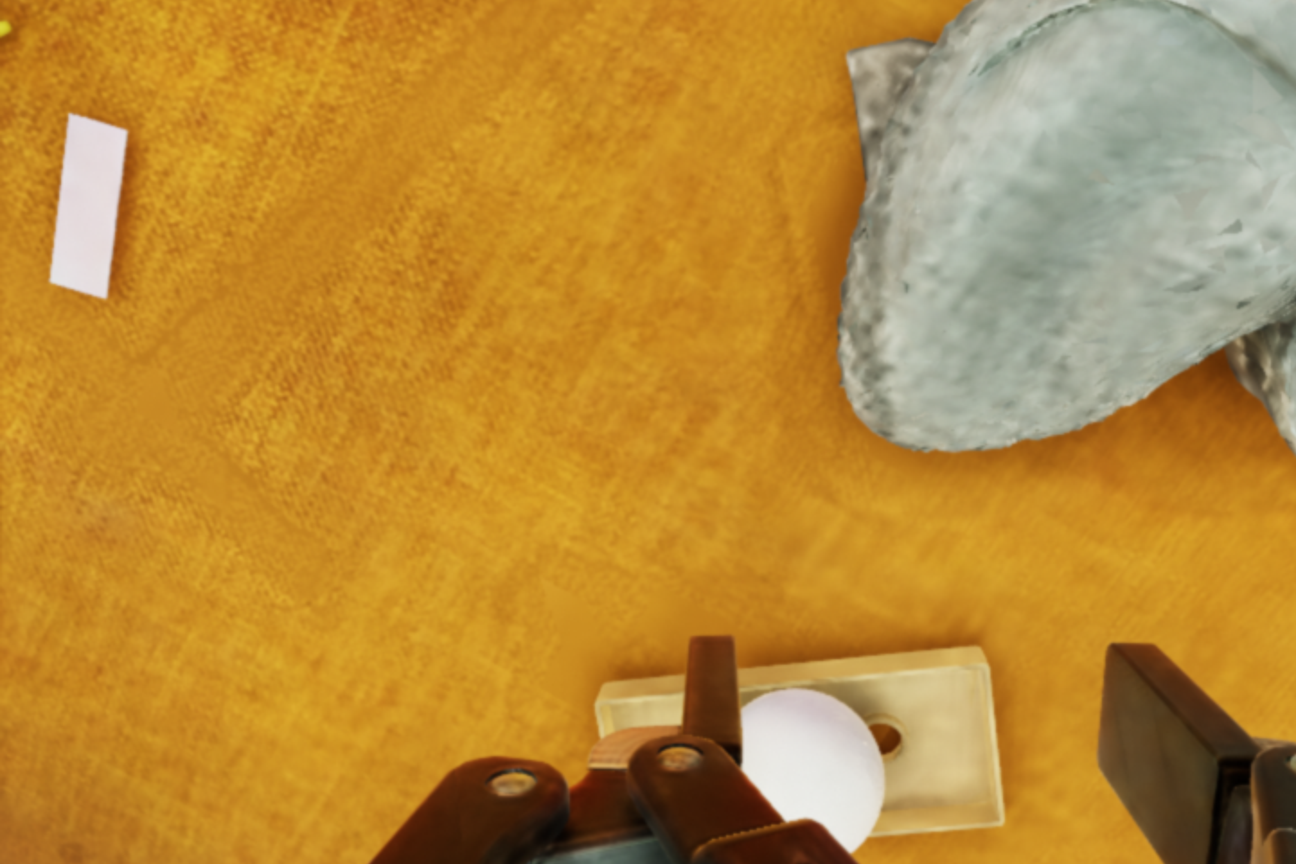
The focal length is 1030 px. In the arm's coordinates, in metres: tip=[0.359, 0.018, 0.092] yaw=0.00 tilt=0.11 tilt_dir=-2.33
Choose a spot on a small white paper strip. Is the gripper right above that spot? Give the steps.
Small white paper strip: pixel (96, 234)
Where the gripper would land: (878, 541)
Gap right in the image ≈ -0.172 m
Gap up in the image ≈ 0.063 m
Image right, in the arm's axes = (cos(yaw), sin(yaw)) = (cos(0.00), sin(0.00)) = (1.000, 0.000)
Image up, in the arm's axes = (-sin(yaw), cos(yaw)) = (0.000, 1.000)
Move = gap right · image right + gap up · image up = -0.172 · (1.000, 0.000) + 0.063 · (0.000, 1.000) = (-0.172, 0.063) m
Goal = tip + move = (0.359, 0.018) + (-0.172, 0.063) = (0.187, 0.081) m
Distance to move = √((-0.172)² + 0.063²) = 0.183 m
Lined up (within 0.02 m)? 0.183 ≥ 0.02, so no
